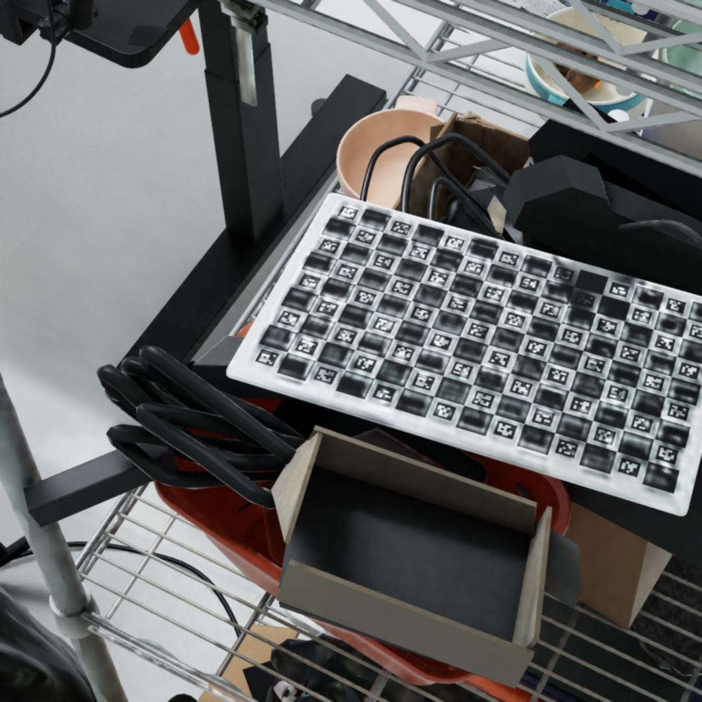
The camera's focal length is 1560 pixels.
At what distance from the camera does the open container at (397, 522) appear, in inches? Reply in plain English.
The camera sees the open container at (397, 522) at a depth of 38 inches.

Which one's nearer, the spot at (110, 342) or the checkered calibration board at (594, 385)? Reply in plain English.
Between the spot at (110, 342) and the checkered calibration board at (594, 385), the one more in the foreground is the checkered calibration board at (594, 385).

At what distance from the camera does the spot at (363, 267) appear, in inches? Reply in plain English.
The estimated depth of the spot at (363, 267) from the camera is 42 inches.

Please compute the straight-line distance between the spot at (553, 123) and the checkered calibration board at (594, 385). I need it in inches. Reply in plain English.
A straight line from the spot at (553, 123) to the checkered calibration board at (594, 385) would be 10 inches long.

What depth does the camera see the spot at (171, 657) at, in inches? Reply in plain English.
From where the picture was taken, the spot at (171, 657) is about 48 inches away.

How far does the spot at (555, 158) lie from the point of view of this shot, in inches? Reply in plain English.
The spot at (555, 158) has a depth from the camera of 44 inches.

